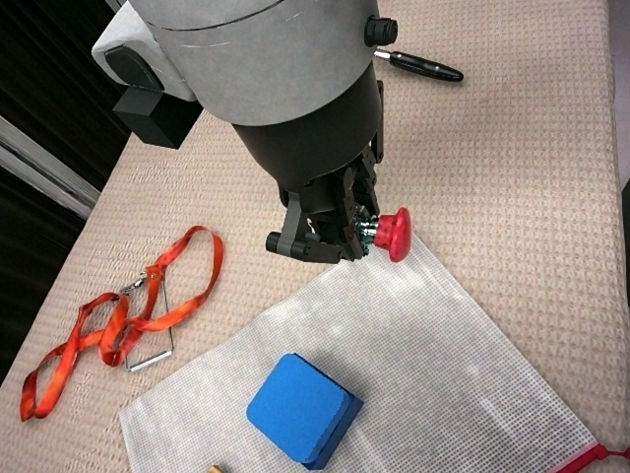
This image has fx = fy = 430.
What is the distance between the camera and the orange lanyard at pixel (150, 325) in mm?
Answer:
447
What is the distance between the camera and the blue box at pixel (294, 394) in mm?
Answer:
325
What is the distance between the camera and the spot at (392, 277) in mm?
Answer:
409
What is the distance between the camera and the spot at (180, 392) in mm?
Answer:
417
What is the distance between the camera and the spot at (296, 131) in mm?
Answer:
184
